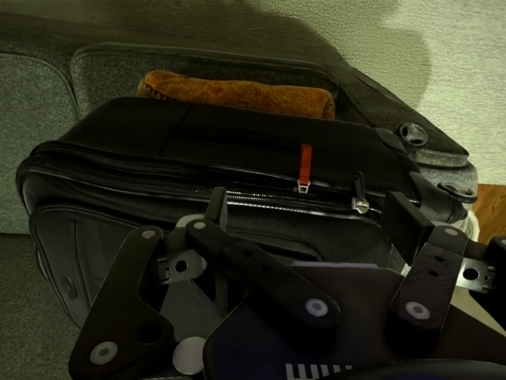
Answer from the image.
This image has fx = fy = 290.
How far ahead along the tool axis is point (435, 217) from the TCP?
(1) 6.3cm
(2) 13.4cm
2
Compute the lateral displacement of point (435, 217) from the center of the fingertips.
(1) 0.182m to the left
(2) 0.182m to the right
2
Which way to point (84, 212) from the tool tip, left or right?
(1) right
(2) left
2
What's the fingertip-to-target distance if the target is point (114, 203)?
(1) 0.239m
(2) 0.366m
1
